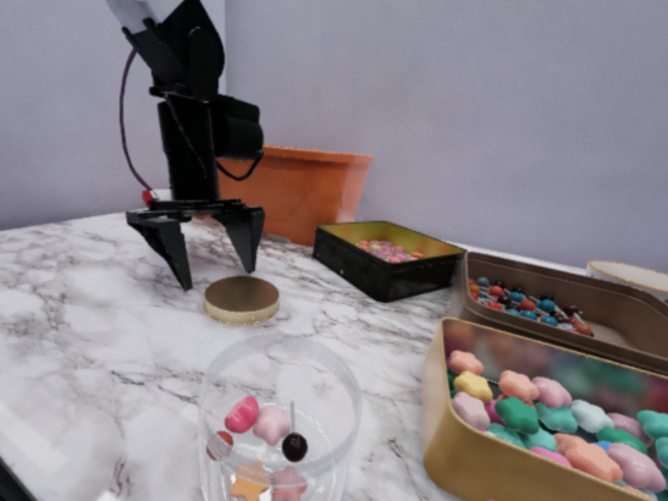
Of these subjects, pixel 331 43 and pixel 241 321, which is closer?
pixel 241 321

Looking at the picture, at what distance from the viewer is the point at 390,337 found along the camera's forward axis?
0.293m

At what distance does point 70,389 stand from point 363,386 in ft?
0.703

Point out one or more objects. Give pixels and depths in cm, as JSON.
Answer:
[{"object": "gold round lid", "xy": [230, 301], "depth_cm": 27.4}, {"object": "puffy star", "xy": [479, 391], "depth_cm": 20.4}]

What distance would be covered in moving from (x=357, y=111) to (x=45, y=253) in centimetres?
69.0

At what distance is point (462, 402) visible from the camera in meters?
0.190

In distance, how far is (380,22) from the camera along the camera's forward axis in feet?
2.174

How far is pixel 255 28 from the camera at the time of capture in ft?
2.430

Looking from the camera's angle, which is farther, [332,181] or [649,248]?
[649,248]

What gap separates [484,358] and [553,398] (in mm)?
47

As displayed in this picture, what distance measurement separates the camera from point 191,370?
0.199 metres

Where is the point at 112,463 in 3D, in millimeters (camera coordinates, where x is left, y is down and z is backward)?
(123, 119, -130)

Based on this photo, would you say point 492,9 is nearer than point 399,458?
No

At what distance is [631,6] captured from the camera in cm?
56.3

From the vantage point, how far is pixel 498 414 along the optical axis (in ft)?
0.654

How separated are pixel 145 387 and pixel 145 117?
660 millimetres

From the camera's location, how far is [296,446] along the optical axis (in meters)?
0.148

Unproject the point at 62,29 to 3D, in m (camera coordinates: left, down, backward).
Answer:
(0.475, -0.381, -0.425)
